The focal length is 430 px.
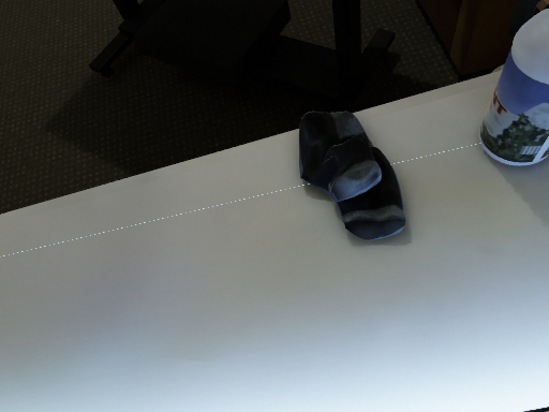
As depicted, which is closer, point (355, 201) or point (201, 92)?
point (355, 201)

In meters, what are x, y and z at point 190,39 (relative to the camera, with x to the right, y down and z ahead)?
(-0.310, -0.615, 1.574)

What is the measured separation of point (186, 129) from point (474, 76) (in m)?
1.074

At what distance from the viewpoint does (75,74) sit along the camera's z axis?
6.327 feet

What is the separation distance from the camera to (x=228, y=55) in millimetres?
1495

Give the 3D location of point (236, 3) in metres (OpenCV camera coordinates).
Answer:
(-0.144, -0.767, 1.619)

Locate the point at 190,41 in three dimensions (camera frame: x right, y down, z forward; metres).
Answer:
(-0.309, -0.605, 1.568)

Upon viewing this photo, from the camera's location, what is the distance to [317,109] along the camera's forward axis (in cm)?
158.9

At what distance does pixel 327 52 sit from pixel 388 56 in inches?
10.81

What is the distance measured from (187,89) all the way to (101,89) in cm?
40.3

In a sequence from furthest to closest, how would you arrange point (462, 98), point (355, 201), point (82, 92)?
point (82, 92) → point (462, 98) → point (355, 201)

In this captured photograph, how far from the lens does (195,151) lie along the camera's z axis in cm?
160.0

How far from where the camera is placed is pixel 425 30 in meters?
1.677

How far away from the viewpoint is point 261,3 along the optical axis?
1.592 m

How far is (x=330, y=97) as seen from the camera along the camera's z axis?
1.443 metres

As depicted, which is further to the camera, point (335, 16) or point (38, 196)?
point (38, 196)

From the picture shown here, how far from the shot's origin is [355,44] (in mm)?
1322

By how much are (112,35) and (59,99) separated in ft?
1.320

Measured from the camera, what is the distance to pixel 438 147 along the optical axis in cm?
54.9

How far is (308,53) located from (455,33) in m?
0.495

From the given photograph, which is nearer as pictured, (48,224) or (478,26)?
(48,224)

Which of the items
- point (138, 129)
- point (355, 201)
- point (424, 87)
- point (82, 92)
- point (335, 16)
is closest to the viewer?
point (355, 201)

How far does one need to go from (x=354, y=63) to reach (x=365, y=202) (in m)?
0.991
